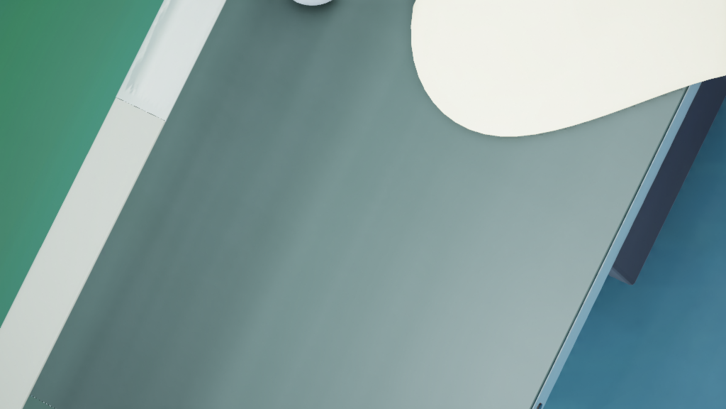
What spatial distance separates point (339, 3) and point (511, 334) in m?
0.246

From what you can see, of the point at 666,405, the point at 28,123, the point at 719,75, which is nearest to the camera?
the point at 719,75

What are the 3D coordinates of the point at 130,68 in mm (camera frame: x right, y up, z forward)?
(-154, 90, 1412)

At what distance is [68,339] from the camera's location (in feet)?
4.558

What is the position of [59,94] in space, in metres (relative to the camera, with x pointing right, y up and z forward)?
(-0.205, 0.074, 1.433)

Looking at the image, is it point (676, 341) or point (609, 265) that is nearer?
point (609, 265)

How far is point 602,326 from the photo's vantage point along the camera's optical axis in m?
2.038

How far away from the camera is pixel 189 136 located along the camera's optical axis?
1.392 metres

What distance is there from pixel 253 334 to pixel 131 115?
0.171 m

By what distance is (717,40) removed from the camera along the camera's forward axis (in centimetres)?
131.3

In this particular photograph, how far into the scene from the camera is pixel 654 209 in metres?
1.975

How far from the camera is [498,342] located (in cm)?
131.7

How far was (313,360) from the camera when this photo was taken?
1345mm

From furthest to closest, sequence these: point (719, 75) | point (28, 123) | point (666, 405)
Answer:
1. point (666, 405)
2. point (28, 123)
3. point (719, 75)

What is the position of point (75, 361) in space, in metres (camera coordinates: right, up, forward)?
(-0.188, -0.102, 1.385)

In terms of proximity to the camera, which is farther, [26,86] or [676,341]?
[676,341]

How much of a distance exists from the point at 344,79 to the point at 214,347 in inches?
7.54

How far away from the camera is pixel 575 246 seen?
1316mm

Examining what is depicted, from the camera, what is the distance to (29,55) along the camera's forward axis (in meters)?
1.445

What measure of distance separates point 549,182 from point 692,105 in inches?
25.20

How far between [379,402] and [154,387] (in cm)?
15.0

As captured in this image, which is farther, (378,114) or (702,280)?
(702,280)

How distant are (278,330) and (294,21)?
203mm
